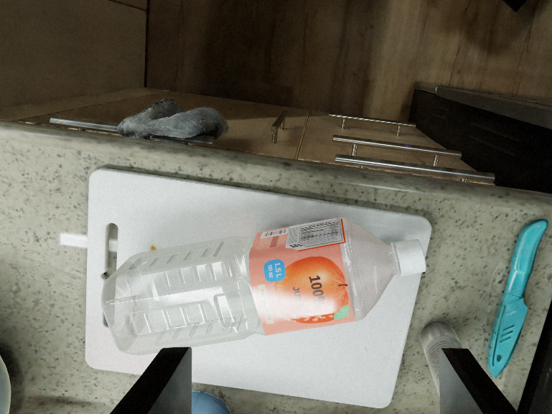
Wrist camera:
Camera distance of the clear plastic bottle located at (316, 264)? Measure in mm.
334 mm
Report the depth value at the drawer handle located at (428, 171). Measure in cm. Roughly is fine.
49 cm
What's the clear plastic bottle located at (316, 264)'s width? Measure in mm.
91 mm
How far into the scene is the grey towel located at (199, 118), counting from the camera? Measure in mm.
501 mm
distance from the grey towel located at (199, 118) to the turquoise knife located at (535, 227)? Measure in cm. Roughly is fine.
41 cm
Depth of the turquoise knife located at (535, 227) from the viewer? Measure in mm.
399 mm
